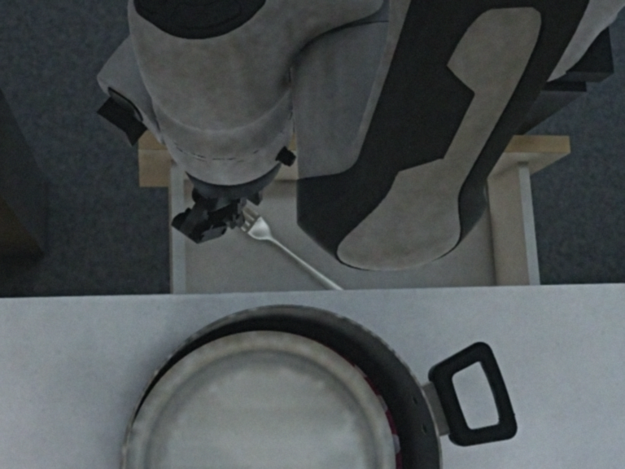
true distance the dish at pixel x=397, y=448 to the fork at pixel x=263, y=232 = 299 mm.
true distance point x=24, y=7 to point x=55, y=79 = 159 mm.
true distance point x=122, y=309 to point x=148, y=247 = 885 mm.
true distance point x=562, y=216 to point x=620, y=407 = 1033 mm.
the dish at pixel x=397, y=448 distance from lens = 702 mm.
which farther the fork at pixel x=263, y=232 or point x=562, y=216 = Point x=562, y=216.
further back: point x=213, y=348 or point x=148, y=247 = Point x=148, y=247.
